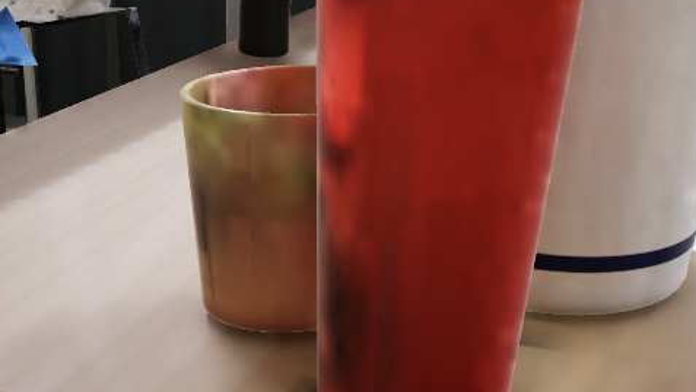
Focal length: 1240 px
Compute the depth of point 356,292 in camera coordinates. Report lengths in cm. Just the number.
34.0

What's the depth of point 617,248 in this frame? Report lengths in cm. Just the number.
43.6

From this vantage point, how far off is point 410,35? Report lengths in cm. Just the number.
31.6

Guess how far point 615,127 is from the lens. Report lengths in cm. Just the number.
41.9

i need the depth for point 272,235
Report lengths in cm. Just the number.
40.6

